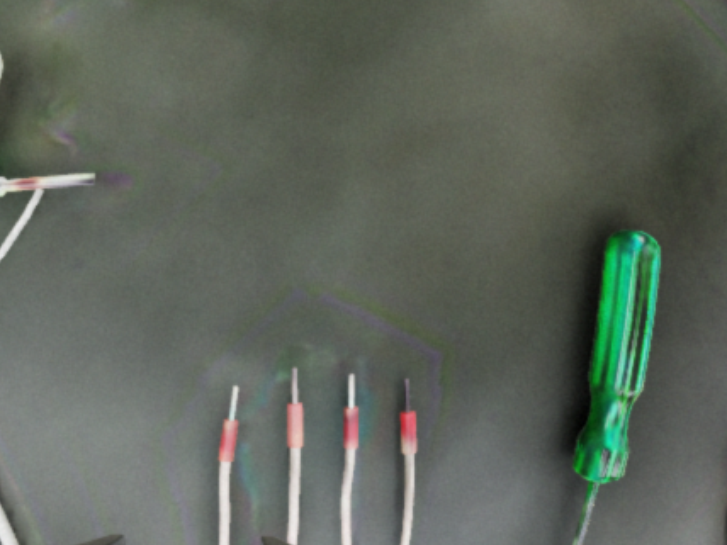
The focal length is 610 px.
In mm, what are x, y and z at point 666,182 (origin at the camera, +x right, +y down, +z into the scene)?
(91, -29, 166)

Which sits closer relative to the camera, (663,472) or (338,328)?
(338,328)

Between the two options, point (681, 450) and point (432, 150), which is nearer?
point (432, 150)

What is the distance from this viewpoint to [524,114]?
15.5cm

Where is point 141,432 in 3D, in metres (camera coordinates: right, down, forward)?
(-0.054, 0.039, 0.138)

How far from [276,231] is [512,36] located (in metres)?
0.08

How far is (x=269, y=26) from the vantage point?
14.0 cm

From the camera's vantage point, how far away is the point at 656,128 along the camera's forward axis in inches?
6.49

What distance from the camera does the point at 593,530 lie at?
0.552 ft

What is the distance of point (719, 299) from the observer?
0.569 ft

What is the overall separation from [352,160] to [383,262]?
0.03 m

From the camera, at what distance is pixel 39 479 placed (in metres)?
0.13

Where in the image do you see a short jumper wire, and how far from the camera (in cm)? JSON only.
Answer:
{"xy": [230, 425], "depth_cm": 13.9}

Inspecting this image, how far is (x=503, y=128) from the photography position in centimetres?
15.4

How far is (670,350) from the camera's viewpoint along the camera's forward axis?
6.68 inches

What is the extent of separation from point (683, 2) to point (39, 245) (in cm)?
20.1

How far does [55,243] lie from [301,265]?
0.06 meters
